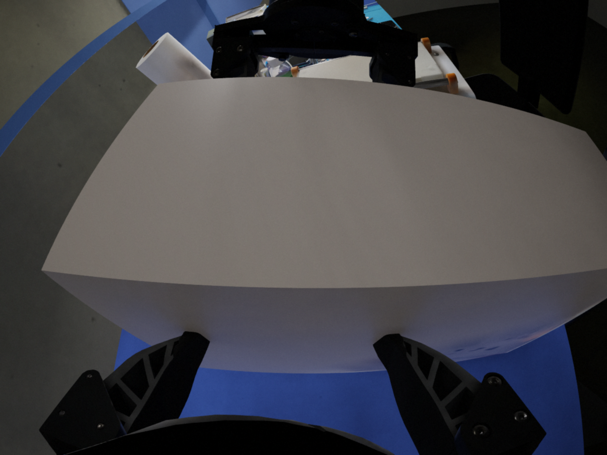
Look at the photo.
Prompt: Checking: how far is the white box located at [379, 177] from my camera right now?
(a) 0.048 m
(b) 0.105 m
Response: b

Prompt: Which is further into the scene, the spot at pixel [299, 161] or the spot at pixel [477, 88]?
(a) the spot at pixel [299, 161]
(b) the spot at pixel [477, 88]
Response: b

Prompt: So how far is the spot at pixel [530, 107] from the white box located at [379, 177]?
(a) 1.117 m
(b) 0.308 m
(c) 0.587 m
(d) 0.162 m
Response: a

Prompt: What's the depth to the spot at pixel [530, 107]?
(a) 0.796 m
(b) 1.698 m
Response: a

